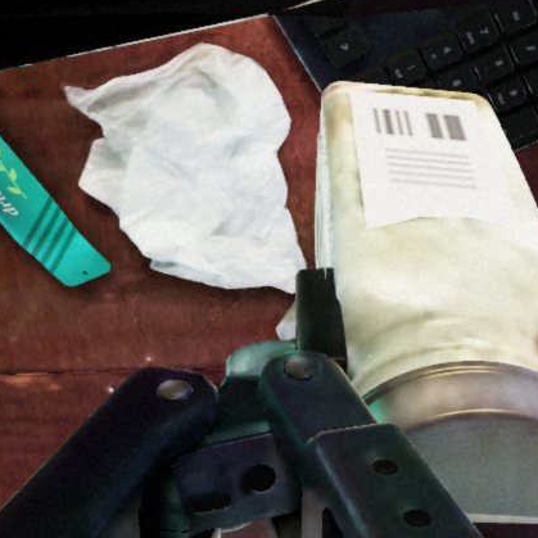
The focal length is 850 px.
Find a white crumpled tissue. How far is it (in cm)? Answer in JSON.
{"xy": [225, 109], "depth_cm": 44.7}
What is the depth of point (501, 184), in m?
0.177
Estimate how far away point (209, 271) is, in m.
0.507
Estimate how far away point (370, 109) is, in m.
0.198
